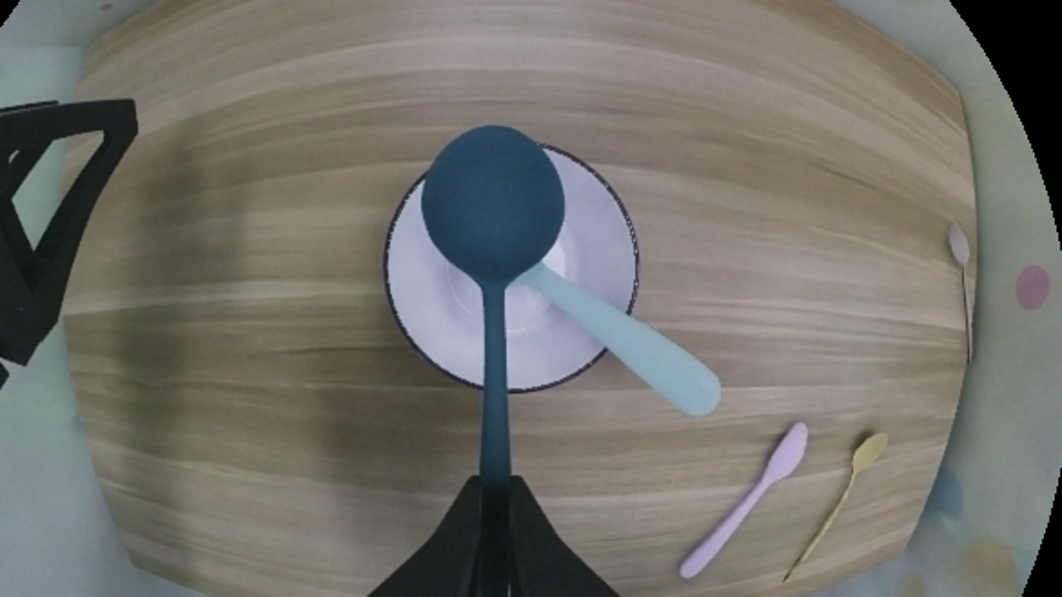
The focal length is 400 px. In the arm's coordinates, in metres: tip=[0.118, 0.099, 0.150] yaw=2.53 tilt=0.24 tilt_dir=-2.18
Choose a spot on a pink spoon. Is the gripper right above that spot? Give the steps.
Pink spoon: at (783, 456)
Spot straight below the gripper: (496, 365)
Gap right in the image: about 0.217 m
Gap up in the image: about -0.069 m
Image right, in the arm's axes = (cos(yaw), sin(yaw)) = (cos(2.53), sin(2.53)) = (-0.819, 0.574)
Image up, in the arm's axes = (-sin(yaw), cos(yaw)) = (-0.574, -0.819)
Move = gap right * image right + gap up * image up = 0.217 * (-0.819, 0.574) + (-0.069) * (-0.574, -0.819) = (-0.138, 0.181) m
Target = tip + move = (0.118, 0.099) + (-0.138, 0.181) = (-0.020, 0.280) m
Distance to move = sqrt((-0.138)^2 + 0.181^2) = 0.228 m
Lined up (within 0.02 m)? 0.228 >= 0.02, so no
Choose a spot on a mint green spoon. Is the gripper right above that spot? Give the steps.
Mint green spoon: at (667, 378)
Spot straight below the gripper: (496, 365)
Gap right in the image: about 0.072 m
Gap up in the image: about 0.015 m (measured parallel to the ground, though from here the point appears below the landing spot)
Image right, in the arm's axes = (cos(yaw), sin(yaw)) = (cos(2.53), sin(2.53)) = (-0.819, 0.574)
Image up, in the arm's axes = (-sin(yaw), cos(yaw)) = (-0.574, -0.819)
Move = gap right * image right + gap up * image up = 0.072 * (-0.819, 0.574) + 0.015 * (-0.574, -0.819) = (-0.068, 0.029) m
Target = tip + move = (0.118, 0.099) + (-0.068, 0.029) = (0.050, 0.128) m
Distance to move = sqrt((-0.068)^2 + 0.029^2) = 0.074 m
Lined up (within 0.02 m)? 0.074 >= 0.02, so no
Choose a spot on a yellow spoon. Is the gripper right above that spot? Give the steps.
Yellow spoon: at (874, 445)
Spot straight below the gripper: (496, 365)
Gap right in the image: about 0.348 m
Gap up in the image: about -0.076 m
Image right, in the arm's axes = (cos(yaw), sin(yaw)) = (cos(2.53), sin(2.53)) = (-0.819, 0.574)
Image up, in the arm's axes = (-sin(yaw), cos(yaw)) = (-0.574, -0.819)
Move = gap right * image right + gap up * image up = 0.348 * (-0.819, 0.574) + (-0.076) * (-0.574, -0.819) = (-0.241, 0.262) m
Target = tip + move = (0.118, 0.099) + (-0.241, 0.262) = (-0.123, 0.361) m
Distance to move = sqrt((-0.241)^2 + 0.262^2) = 0.356 m
Lined up (within 0.02 m)? 0.356 >= 0.02, so no
